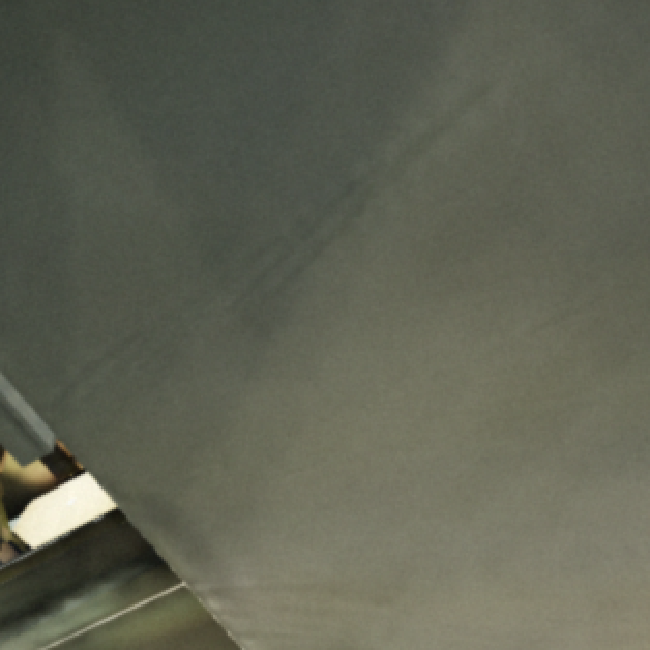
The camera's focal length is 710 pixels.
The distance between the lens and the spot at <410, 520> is 33 centimetres.
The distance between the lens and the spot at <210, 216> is 25 centimetres.
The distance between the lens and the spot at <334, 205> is 25 centimetres.
